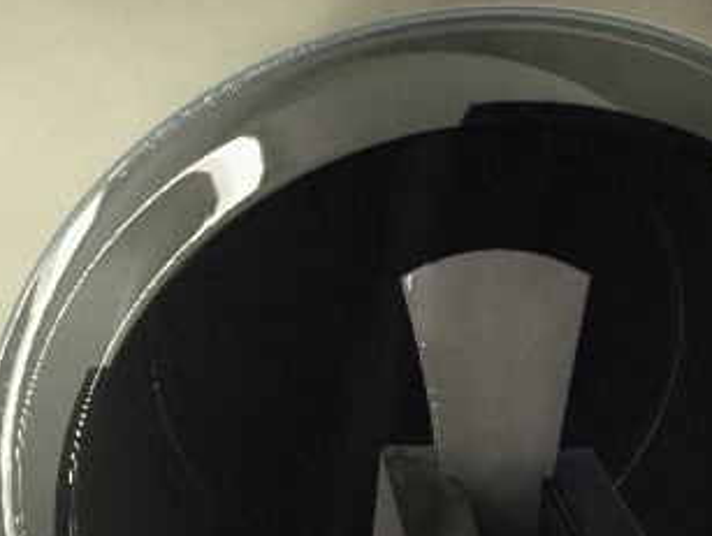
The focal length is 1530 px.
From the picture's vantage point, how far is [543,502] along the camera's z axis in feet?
0.530

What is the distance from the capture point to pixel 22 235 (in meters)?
0.272

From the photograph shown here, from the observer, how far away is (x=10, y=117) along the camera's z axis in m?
0.266

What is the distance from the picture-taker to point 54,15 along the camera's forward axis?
26.2 centimetres

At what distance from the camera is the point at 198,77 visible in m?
0.267

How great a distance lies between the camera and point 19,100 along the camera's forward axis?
0.265 meters

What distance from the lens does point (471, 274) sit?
0.532 feet
